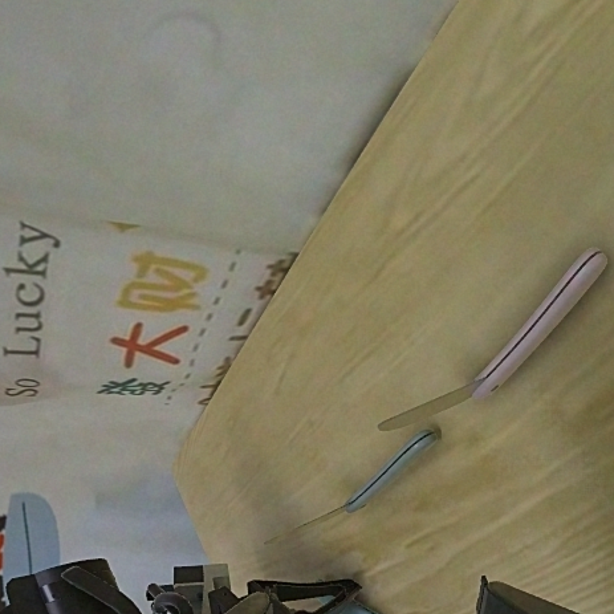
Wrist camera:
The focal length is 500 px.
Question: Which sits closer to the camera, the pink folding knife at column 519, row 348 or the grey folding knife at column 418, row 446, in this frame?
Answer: pink folding knife

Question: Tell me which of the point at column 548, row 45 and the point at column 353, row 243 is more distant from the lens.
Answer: point at column 353, row 243

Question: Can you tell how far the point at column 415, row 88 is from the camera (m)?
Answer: 0.255

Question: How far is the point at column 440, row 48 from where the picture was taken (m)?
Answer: 0.238

